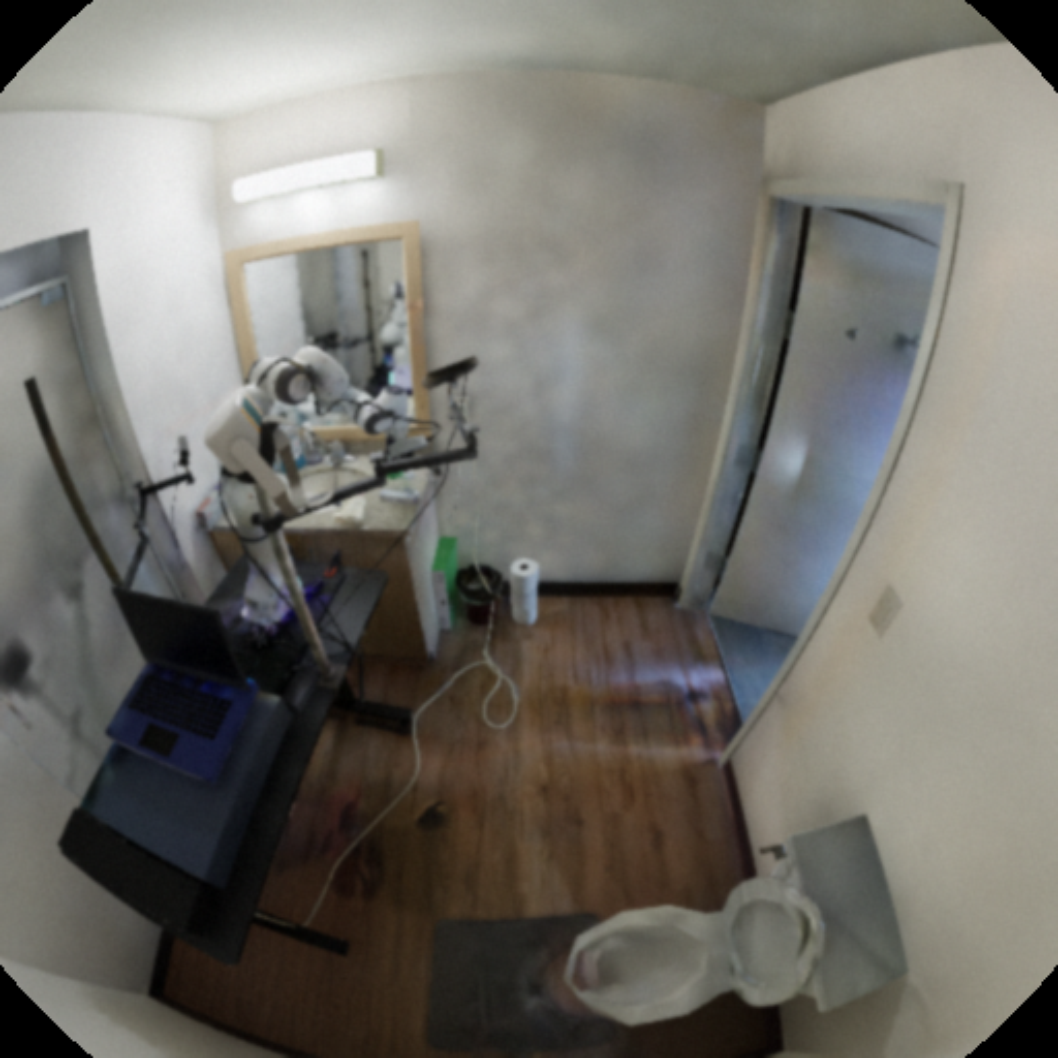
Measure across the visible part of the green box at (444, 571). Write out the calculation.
Actual span: about 45.8 cm
Edge pixels: (443, 537), (447, 628)
Span in pixels = sqrt((447 - 443)^2 + (628 - 537)^2) = 91 px
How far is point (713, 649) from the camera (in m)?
2.232
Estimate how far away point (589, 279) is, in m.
1.590
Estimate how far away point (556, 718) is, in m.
1.932
